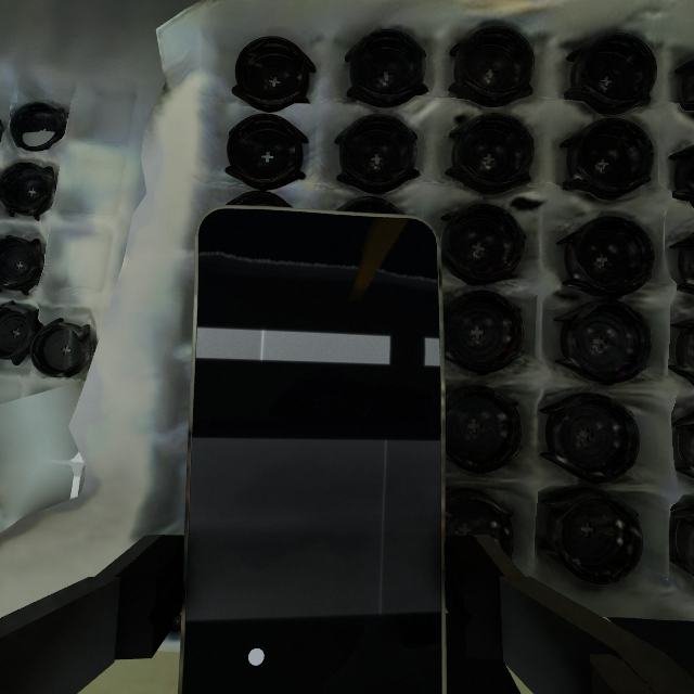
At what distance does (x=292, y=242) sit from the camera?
72mm

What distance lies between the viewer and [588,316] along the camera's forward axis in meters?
0.14

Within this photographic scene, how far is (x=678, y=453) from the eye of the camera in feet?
0.45

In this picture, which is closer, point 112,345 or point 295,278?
point 295,278

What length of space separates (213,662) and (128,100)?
390 mm

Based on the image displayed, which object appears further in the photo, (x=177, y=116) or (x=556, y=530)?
(x=177, y=116)

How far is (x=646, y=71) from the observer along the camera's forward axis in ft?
0.48

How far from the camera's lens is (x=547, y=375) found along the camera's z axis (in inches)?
5.26

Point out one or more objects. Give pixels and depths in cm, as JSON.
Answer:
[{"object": "black smartphone", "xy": [333, 515], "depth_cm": 6.8}]

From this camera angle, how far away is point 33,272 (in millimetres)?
211

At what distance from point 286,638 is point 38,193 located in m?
0.37

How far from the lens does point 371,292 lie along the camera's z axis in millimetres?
72

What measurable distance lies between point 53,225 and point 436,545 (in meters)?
0.35

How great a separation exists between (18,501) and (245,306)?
0.976ft

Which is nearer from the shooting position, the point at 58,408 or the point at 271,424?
the point at 271,424

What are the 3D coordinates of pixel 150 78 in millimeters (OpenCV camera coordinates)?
(-177, -242, 223)

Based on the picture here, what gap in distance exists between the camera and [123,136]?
0.745 feet

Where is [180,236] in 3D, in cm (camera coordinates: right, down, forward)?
(-9.9, -6.5, 14.7)
